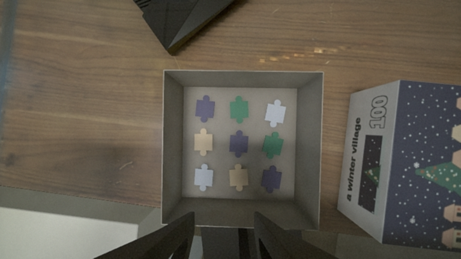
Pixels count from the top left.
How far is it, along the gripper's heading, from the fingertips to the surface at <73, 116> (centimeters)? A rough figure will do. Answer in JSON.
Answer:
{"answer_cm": 10}
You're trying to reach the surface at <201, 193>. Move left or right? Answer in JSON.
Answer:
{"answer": "left"}
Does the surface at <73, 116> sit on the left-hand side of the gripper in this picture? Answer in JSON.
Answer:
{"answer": true}
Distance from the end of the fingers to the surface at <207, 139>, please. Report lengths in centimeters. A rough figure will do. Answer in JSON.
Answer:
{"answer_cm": 10}
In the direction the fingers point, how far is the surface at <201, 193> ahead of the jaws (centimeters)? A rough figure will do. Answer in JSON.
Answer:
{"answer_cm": 9}
